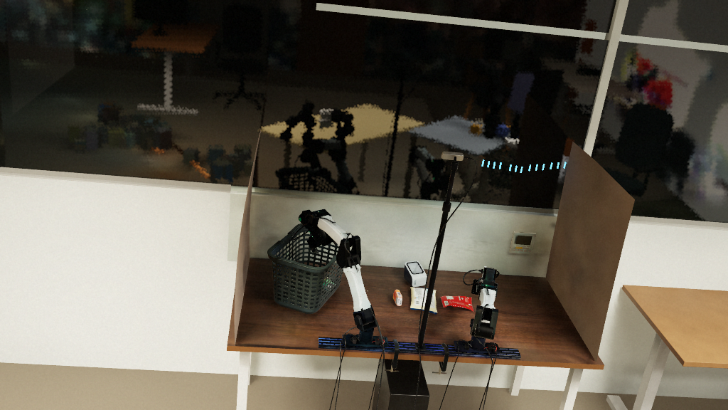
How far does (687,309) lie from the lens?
399.1 centimetres

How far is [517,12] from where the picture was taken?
361.7 centimetres

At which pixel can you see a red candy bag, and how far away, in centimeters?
[447,300], 374.4 centimeters

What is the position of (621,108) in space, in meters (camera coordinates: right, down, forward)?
(1.296, -0.485, 3.825)

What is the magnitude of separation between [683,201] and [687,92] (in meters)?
0.607

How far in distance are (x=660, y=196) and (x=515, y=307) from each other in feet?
3.336

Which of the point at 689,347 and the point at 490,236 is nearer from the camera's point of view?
the point at 689,347

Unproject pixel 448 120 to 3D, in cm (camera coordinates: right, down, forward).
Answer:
(42.3, -42.0, 378.7)

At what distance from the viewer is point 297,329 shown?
3397 millimetres

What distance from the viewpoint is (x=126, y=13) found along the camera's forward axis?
3.475 m

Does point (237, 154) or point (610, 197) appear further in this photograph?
point (237, 154)

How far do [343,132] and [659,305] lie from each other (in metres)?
1.892

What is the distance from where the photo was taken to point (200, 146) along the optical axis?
375.2 cm

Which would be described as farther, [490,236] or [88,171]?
[490,236]

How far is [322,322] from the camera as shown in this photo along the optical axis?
11.399 ft

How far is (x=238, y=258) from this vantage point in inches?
123.99

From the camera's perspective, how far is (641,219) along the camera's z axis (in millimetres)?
4075

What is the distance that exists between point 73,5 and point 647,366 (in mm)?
3349

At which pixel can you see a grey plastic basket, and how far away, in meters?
(311, 297), 3.445 meters

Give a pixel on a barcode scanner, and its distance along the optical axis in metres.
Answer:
(412,269), 3.935 metres
